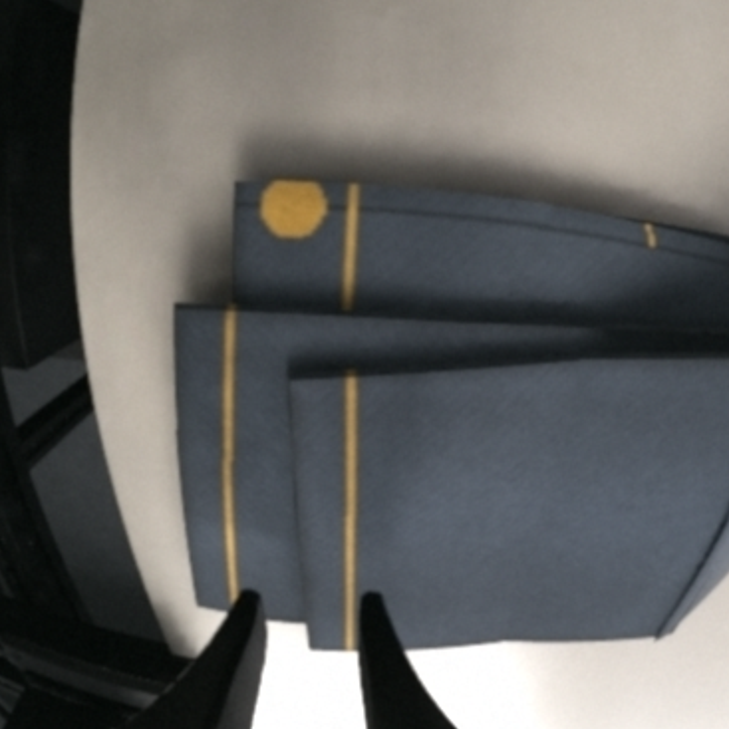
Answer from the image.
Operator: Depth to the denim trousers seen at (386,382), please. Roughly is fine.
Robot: 11 centimeters
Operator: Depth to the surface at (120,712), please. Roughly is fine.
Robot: 15 centimeters
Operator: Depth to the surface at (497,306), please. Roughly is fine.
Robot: 11 centimeters
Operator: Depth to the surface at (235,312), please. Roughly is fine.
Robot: 11 centimeters
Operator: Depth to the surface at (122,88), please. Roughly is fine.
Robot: 10 centimeters
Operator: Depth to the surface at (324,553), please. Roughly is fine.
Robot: 13 centimeters
